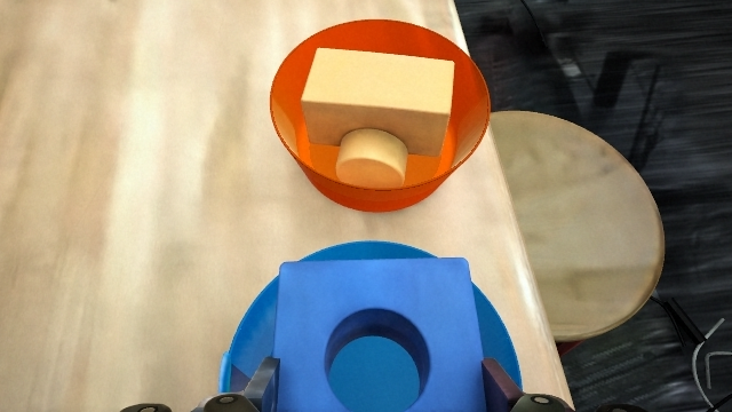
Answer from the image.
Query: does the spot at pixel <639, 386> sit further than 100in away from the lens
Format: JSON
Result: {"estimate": false}
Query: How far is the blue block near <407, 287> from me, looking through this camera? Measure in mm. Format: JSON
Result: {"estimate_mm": 185}
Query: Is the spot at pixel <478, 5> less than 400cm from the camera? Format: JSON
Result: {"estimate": true}
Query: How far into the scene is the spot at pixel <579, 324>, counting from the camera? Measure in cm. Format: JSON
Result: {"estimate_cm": 56.3}
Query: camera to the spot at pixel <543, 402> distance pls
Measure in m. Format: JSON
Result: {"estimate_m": 0.130}
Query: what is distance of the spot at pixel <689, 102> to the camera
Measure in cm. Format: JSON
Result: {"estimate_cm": 162.4}
